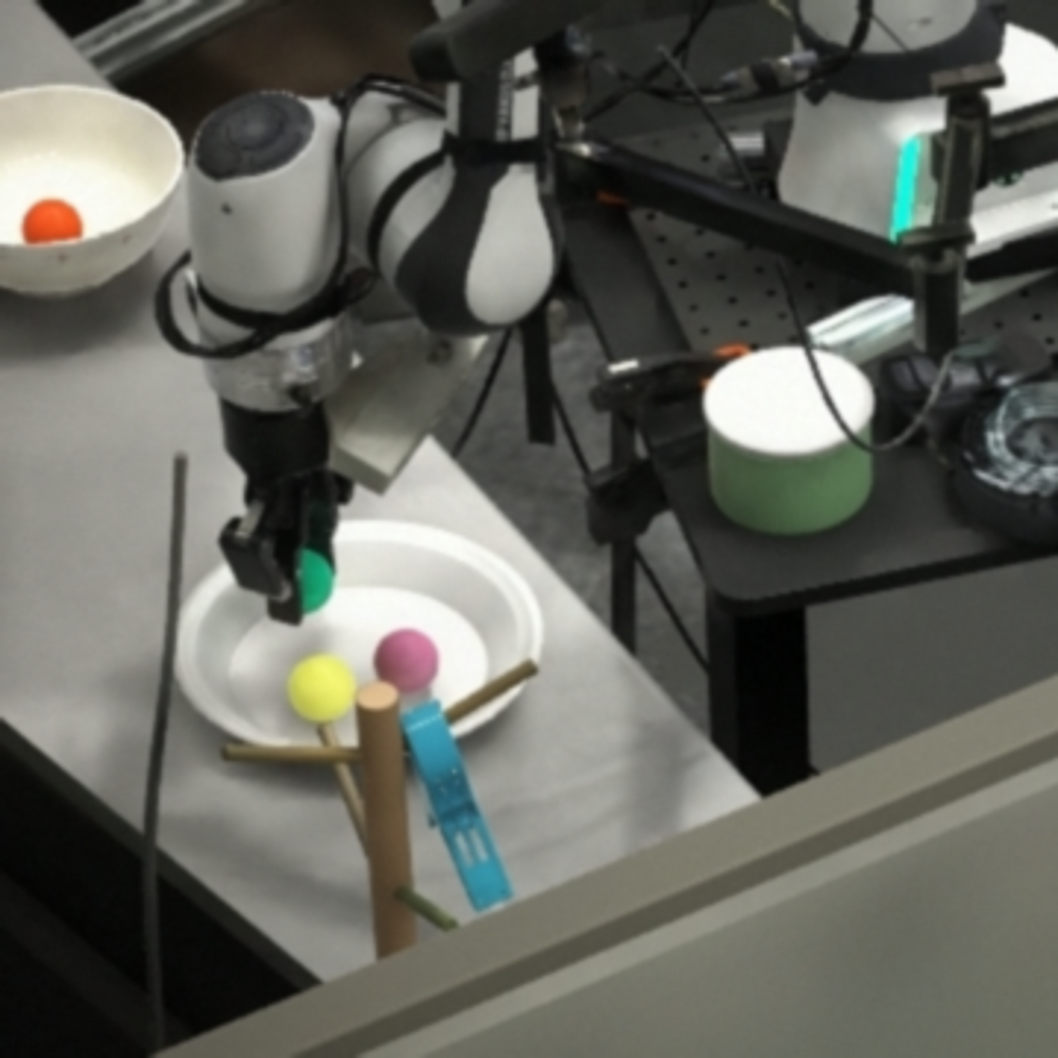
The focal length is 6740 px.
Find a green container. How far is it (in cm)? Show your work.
Position in the image: (797, 483)
Edges: (711, 479), (869, 492)
Size in pixels = √((869 − 711)² + (492 − 479)²) = 159 px
True size ≈ 9.7 cm
Distance = focal length × true size ÷ size in pixels = 6740 × 9.7 ÷ 159 = 411.2 cm
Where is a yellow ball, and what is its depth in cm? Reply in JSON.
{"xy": [315, 674], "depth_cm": 402.7}
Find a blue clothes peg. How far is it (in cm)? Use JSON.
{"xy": [454, 800], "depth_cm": 358.6}
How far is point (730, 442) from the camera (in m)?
4.073
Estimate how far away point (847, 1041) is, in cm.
271.4
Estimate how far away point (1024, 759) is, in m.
2.699
